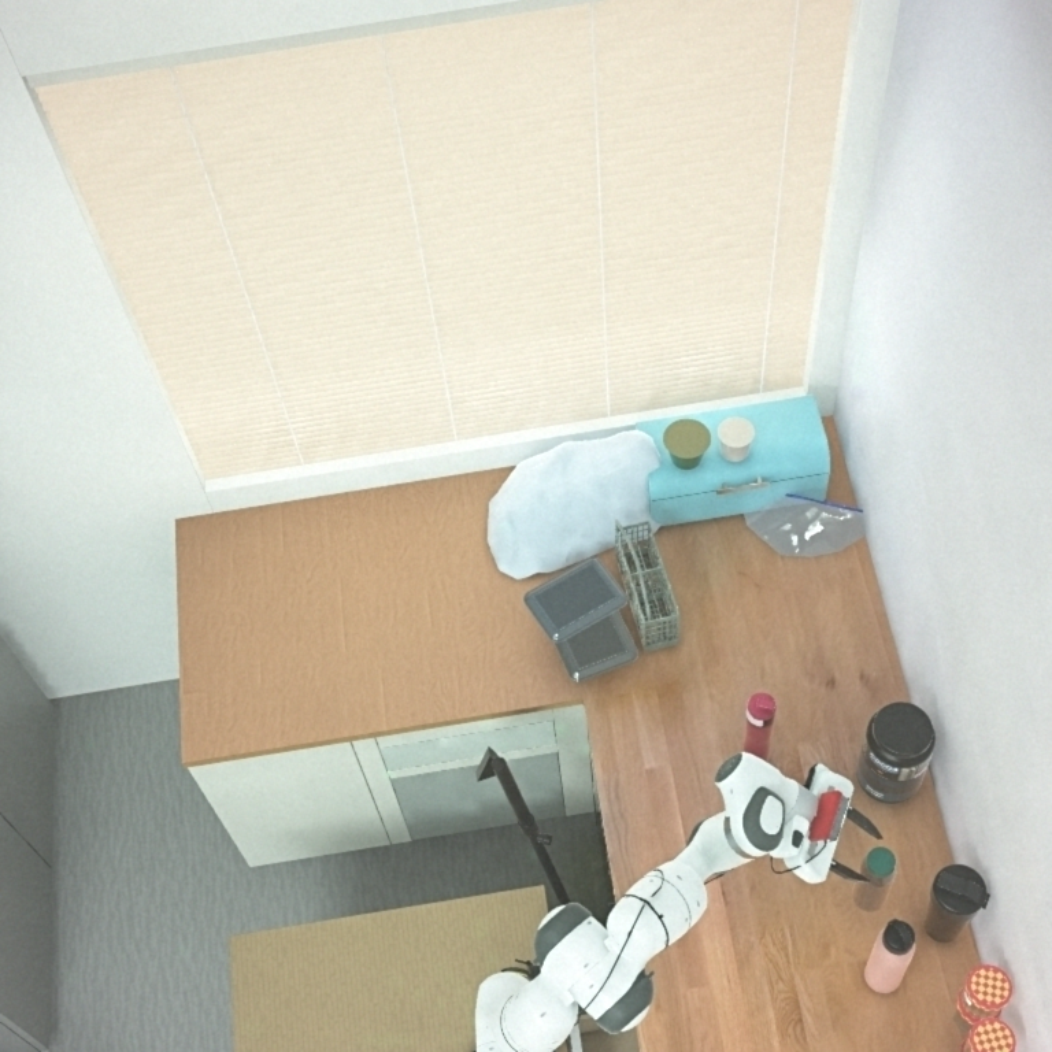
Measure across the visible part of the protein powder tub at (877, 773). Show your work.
True span ~ 12.7 cm
Edge pixels: (860, 750), (925, 770)
Span in the image = sqrt((925 - 860)**2 + (770 - 750)**2) = 68 px
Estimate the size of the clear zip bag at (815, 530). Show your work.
True span ~ 25.6 cm
Edge pixels: (743, 515), (857, 539)
Span in the image = sqrt((857 - 743)**2 + (539 - 515)**2) = 116 px
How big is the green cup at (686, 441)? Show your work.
True span ~ 10.7 cm
Edge pixels: (686, 419), (686, 469)
Span in the image = 469 - 419 = 50 px
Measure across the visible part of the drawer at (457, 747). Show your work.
True span ~ 37.7 cm
Edge pixels: (383, 759), (554, 732)
Span in the image = sqrt((554 - 383)**2 + (759 - 732)**2) = 173 px
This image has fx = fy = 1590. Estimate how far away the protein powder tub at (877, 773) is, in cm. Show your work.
Distance = focal length * true span / span in the image = 1590 * 12.7 / 68 = 297.0 cm
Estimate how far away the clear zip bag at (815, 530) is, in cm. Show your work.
Distance = focal length * true span / span in the image = 1590 * 25.6 / 116 = 350.9 cm
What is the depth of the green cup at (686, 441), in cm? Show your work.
Distance = focal length * true span / span in the image = 1590 * 10.7 / 50 = 340.3 cm
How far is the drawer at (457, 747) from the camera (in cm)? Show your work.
Distance = focal length * true span / span in the image = 1590 * 37.7 / 173 = 346.5 cm
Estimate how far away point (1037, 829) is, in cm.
251.1
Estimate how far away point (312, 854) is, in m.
3.854
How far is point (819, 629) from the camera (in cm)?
336.4
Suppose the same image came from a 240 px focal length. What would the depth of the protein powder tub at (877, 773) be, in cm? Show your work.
Distance = focal length * true span / span in the image = 240 * 12.7 / 68 = 44.8 cm
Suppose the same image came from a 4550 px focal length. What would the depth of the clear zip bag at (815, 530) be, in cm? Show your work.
Distance = focal length * true span / span in the image = 4550 * 25.6 / 116 = 1004.1 cm
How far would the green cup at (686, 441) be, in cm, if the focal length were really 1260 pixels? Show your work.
Distance = focal length * true span / span in the image = 1260 * 10.7 / 50 = 269.6 cm
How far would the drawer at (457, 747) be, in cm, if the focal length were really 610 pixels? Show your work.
Distance = focal length * true span / span in the image = 610 * 37.7 / 173 = 132.9 cm
